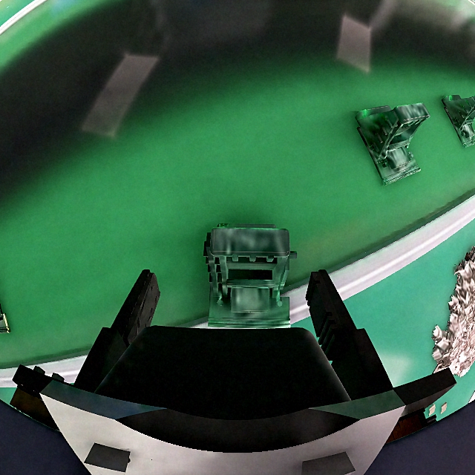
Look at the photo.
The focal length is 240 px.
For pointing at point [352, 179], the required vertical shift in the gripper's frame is up.
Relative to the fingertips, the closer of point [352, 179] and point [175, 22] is point [352, 179].
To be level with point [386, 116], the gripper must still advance 97 mm.
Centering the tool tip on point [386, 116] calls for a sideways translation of 120 mm right.
